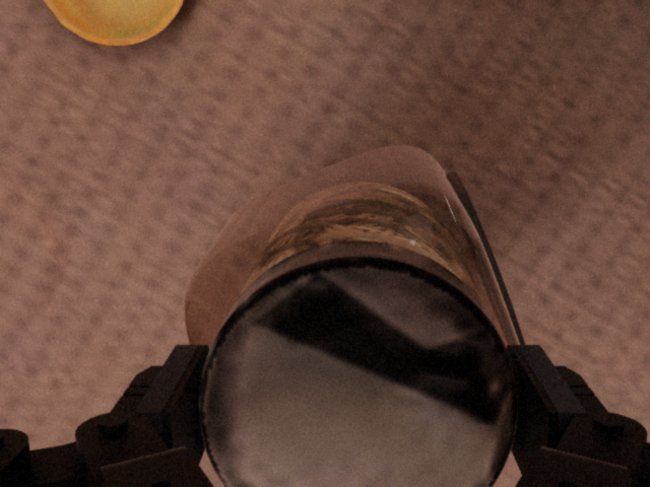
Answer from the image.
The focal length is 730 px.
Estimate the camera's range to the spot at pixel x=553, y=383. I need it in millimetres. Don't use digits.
one hundred forty-one millimetres
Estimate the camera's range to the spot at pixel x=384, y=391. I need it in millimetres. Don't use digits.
one hundred fifty-two millimetres
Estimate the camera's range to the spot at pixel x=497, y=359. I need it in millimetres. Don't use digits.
one hundred forty-nine millimetres
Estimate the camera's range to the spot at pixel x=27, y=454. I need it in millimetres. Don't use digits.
one hundred nineteen millimetres
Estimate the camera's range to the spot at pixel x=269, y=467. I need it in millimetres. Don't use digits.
one hundred fifty-seven millimetres
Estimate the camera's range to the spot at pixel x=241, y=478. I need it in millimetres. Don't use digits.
one hundred fifty-eight millimetres
